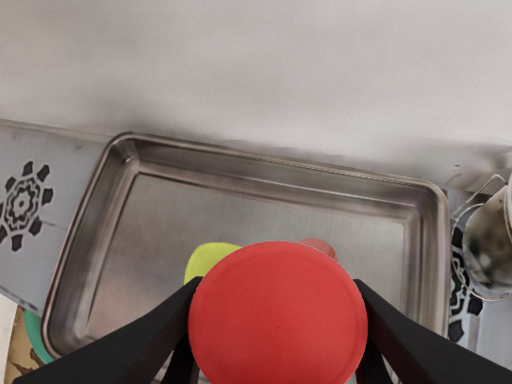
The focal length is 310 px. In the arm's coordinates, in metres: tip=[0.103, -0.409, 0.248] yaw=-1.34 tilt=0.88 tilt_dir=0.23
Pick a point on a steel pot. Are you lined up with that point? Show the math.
Steel pot: pixel (493, 235)
Where the gripper would land, going straight down: (278, 314)
Offset right in the image ≈ 0.246 m
Offset up in the image ≈ 0.063 m
Image right, in the arm's axes = (cos(yaw), sin(yaw)) = (cos(-1.34), sin(-1.34)) = (0.229, -0.973)
Image up, in the arm's axes = (-sin(yaw), cos(yaw)) = (0.973, 0.229)
Move = offset right × image right + offset up × image up = 0.246 × (0.229, -0.973) + 0.063 × (0.973, 0.229) = (0.118, -0.225) m
Goal = tip + move = (0.103, -0.409) + (0.118, -0.225) = (0.221, -0.634) m
Distance to move = √(0.118² + (-0.225)²) = 0.254 m
Lined up (within 0.02 m)? 0.254 ≥ 0.02, so no
